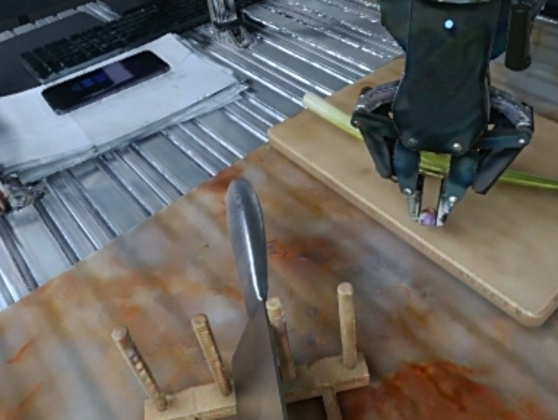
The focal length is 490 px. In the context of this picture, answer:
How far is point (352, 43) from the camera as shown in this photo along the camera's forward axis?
732 mm

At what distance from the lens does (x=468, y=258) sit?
403 mm

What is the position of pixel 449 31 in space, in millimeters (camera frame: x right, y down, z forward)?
(96, -100, 266)

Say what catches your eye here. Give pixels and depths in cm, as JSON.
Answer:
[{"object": "scallion", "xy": [506, 177], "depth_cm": 44.8}, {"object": "black keyboard", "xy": [102, 43], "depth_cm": 76.6}, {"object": "wooden rack", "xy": [159, 416], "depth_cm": 34.4}, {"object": "black smartphone", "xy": [119, 81], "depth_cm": 67.6}]

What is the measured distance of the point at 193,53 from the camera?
73.3 cm

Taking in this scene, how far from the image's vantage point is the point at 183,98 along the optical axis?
2.067 feet

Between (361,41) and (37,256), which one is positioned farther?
(361,41)

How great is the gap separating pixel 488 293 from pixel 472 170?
0.348ft

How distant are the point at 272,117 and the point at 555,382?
0.407 meters

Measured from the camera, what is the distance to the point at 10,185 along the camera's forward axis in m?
0.520

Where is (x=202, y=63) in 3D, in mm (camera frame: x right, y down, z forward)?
(-110, -211, 701)

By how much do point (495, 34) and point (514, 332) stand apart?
0.732 feet

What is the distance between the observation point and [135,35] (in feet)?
2.535

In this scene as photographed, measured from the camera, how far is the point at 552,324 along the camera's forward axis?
37.2cm

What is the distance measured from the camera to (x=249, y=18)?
2.713 ft

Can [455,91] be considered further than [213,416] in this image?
No

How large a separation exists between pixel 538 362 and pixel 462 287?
0.250ft

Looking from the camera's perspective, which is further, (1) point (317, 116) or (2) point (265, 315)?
(1) point (317, 116)
